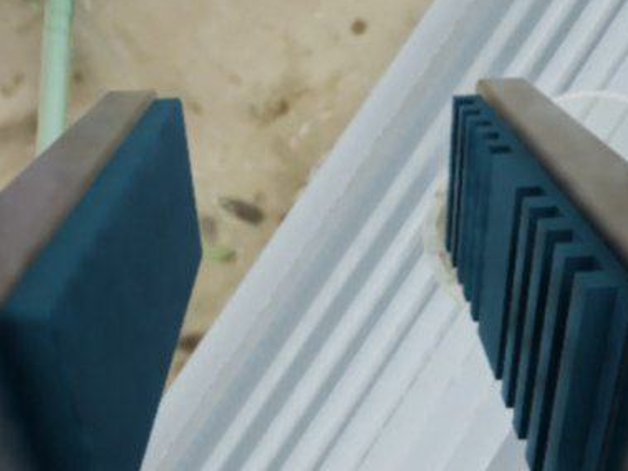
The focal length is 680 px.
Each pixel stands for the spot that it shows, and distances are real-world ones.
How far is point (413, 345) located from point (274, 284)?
1.72 inches

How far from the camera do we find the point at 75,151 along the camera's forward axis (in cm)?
6.3

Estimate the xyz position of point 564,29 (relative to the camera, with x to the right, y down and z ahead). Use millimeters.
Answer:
(76, -63, 205)

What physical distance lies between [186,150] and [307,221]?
0.116m

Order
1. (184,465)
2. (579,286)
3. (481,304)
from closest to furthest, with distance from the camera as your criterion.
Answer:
1. (579,286)
2. (481,304)
3. (184,465)

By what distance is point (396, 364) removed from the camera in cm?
18.8

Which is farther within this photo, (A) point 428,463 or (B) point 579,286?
(A) point 428,463

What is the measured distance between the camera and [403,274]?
0.198m

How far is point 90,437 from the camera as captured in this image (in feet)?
0.149

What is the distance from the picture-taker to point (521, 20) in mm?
205

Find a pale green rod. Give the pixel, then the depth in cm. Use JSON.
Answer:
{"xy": [52, 115], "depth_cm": 21.1}

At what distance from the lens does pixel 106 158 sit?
0.203ft

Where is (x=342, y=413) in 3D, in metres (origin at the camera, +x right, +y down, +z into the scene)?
(0.007, 0.045, 0.168)

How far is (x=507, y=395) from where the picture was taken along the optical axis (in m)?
0.060

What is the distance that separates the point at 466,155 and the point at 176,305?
35mm

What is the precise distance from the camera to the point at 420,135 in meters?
0.201

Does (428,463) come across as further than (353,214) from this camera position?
No

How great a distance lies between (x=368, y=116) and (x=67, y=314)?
0.544 feet
